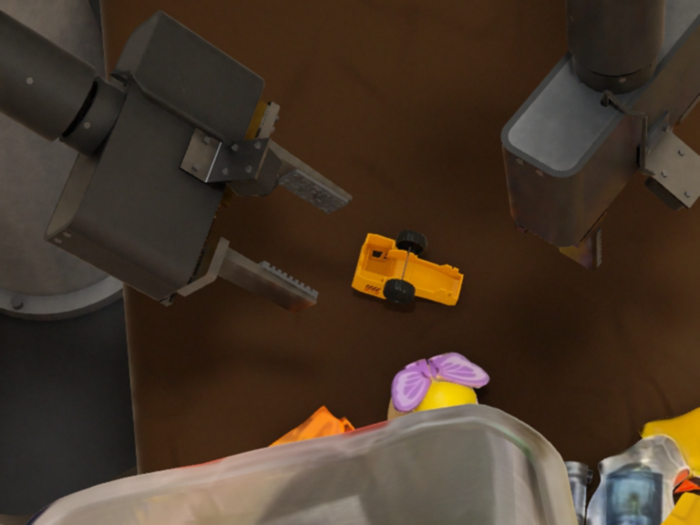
The yellow toy truck near x=399, y=270 appears at a camera distance of 50.3 inches.
The point at x=142, y=106 lies at roughly 42.8 inches from the camera.
The 3D distance between the point at x=660, y=464 and the yellow toy truck near x=399, y=270 comes to 8.5 inches.
